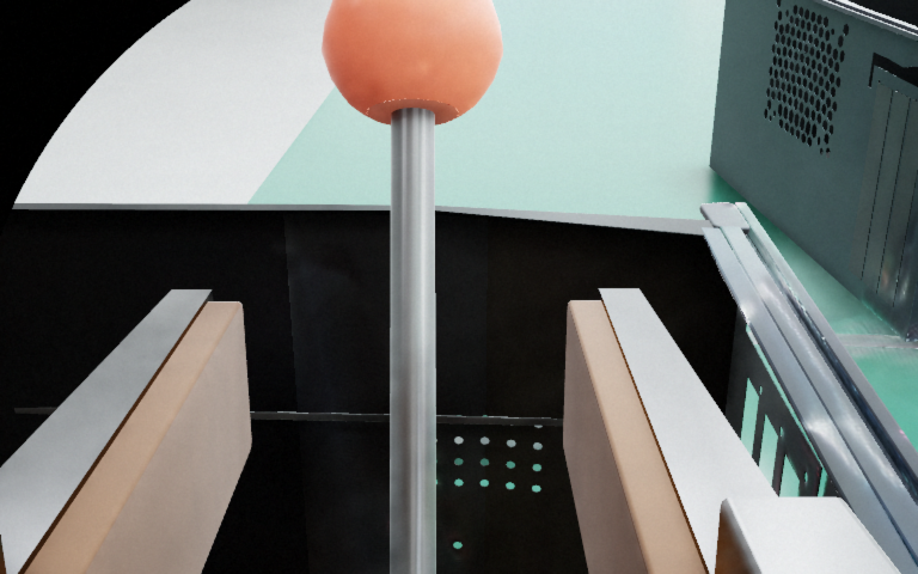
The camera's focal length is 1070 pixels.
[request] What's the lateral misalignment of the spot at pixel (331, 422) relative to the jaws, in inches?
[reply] About 1.4 in left.
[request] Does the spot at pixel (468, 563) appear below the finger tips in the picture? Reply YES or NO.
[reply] YES.
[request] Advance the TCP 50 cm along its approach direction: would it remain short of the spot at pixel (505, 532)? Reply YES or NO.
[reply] NO
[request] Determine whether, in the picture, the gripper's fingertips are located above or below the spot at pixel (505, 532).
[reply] The gripper's fingertips appear above the spot at pixel (505, 532) in the picture.
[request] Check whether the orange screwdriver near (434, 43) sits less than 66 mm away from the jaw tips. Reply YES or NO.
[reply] YES
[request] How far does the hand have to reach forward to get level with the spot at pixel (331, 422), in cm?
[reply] The spot at pixel (331, 422): 21.9 cm.
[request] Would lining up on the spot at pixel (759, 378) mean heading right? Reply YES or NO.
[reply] YES
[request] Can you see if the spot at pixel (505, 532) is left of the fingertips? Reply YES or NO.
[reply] NO
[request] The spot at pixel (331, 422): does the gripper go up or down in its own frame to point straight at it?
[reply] In the end effector's frame, the vertical direction toward the spot at pixel (331, 422) is down.
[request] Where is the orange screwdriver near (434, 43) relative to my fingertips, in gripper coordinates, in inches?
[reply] You'd move 0.1 in right, 1.1 in up and 0.6 in forward.
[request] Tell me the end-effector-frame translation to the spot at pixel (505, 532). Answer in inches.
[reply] Measured from the fingertips in the gripper's own frame, the spot at pixel (505, 532) lies 0.8 in right, 5.9 in down and 8.7 in forward.
